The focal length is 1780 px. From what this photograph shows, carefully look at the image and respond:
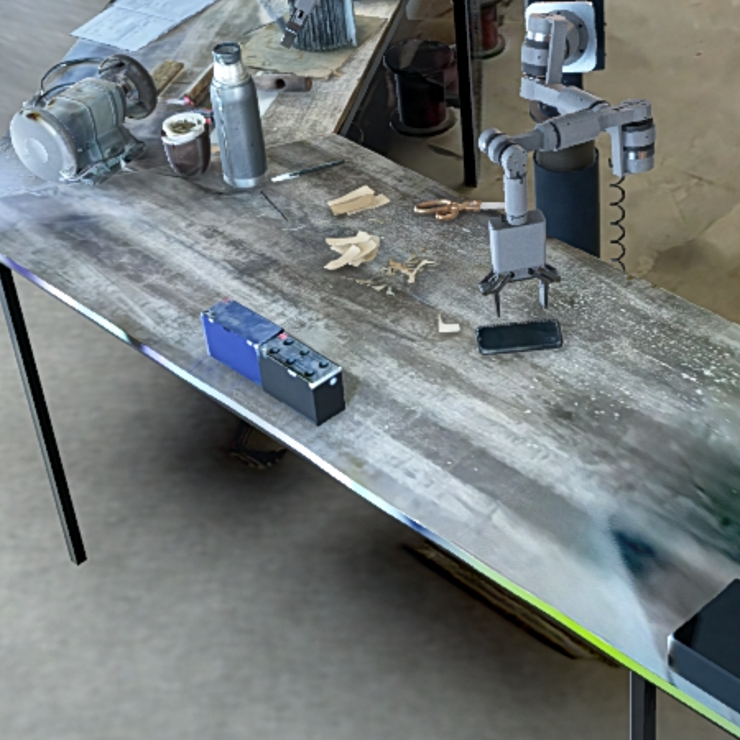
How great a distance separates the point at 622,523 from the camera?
286.5 centimetres

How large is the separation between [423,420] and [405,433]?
46 millimetres

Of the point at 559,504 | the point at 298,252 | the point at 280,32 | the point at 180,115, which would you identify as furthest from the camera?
the point at 280,32

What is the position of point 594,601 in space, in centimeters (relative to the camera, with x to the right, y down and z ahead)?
(34.7, 35.7, 273.6)

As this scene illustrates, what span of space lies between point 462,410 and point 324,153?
3.093ft

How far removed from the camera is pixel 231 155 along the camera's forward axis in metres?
3.725

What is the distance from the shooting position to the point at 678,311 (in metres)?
3.297

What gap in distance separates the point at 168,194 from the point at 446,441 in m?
1.033

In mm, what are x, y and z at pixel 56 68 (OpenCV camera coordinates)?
(-748, -721, 4268)

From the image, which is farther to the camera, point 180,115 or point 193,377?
point 180,115

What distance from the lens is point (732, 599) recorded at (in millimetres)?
2616

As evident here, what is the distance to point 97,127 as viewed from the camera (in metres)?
3.824

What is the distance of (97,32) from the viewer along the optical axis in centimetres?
444.3

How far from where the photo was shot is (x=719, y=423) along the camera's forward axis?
303.7 cm

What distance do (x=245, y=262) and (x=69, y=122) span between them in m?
0.539

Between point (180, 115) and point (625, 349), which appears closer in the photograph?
point (625, 349)

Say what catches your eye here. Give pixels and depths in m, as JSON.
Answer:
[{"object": "grey bench grinder", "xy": [84, 112], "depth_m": 3.781}, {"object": "black phone", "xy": [497, 339], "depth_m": 3.262}, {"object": "black battery", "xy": [321, 395], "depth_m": 3.097}, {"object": "grey thermos flask", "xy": [245, 171], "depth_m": 3.745}, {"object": "blue battery", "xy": [231, 344], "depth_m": 3.236}]

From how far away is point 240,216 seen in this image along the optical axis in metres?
3.688
